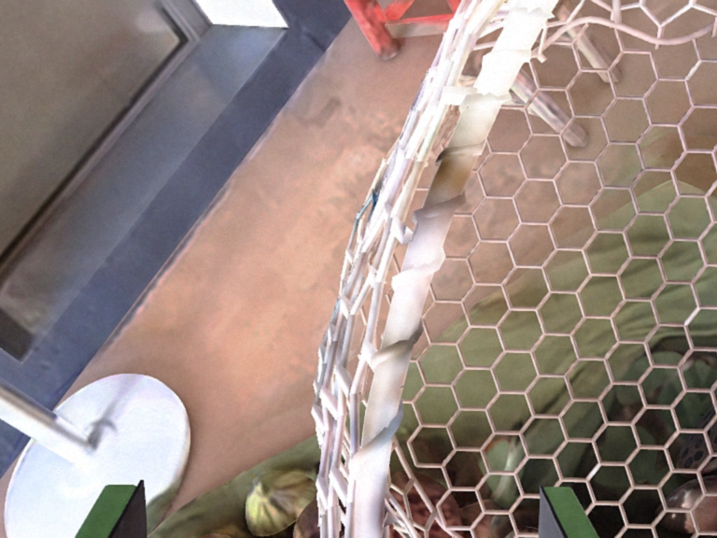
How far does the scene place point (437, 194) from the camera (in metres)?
0.202

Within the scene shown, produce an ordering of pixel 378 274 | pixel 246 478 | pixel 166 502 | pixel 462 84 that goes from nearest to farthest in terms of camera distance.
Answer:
pixel 378 274
pixel 462 84
pixel 246 478
pixel 166 502

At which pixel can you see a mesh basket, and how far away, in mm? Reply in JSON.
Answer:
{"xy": [421, 249], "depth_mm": 203}

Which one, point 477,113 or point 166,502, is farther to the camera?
point 166,502

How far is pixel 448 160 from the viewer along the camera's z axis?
7.90 inches

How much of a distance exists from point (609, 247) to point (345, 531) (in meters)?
0.920

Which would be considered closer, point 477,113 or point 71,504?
point 477,113

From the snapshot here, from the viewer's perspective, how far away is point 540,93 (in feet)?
4.421

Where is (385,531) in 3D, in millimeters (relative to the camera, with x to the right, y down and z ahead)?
(7, 68, 221)

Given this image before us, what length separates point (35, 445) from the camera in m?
1.485

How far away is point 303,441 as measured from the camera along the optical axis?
125.5cm

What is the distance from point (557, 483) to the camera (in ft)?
2.062

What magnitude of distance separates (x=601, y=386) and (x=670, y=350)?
9.9 cm

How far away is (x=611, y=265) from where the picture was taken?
108.6cm

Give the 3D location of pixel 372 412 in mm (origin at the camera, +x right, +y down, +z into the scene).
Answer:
(3, 36, 213)

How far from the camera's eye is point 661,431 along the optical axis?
104.4cm

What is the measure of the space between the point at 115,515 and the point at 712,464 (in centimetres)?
88.0

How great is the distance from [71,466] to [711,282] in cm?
101.2
